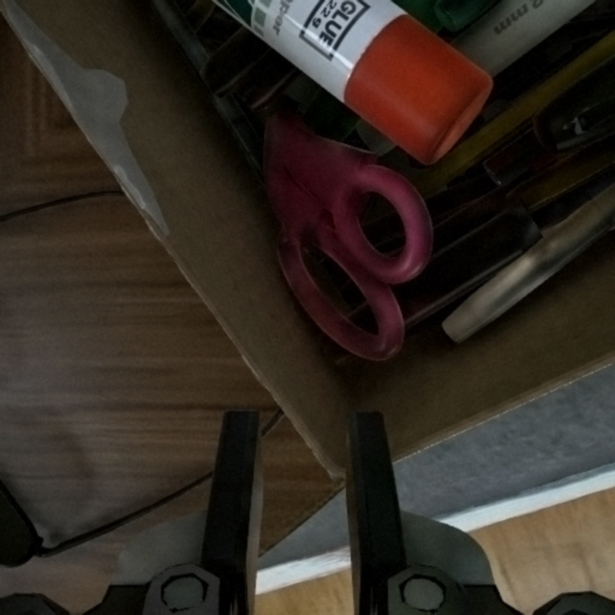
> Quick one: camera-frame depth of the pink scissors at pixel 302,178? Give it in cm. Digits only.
20.3
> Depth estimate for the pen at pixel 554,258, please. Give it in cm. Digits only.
18.5
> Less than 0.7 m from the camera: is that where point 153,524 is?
Yes
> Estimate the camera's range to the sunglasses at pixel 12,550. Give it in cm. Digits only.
30.5
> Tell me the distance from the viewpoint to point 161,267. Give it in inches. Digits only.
11.1
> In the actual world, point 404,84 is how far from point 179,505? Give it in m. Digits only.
0.209
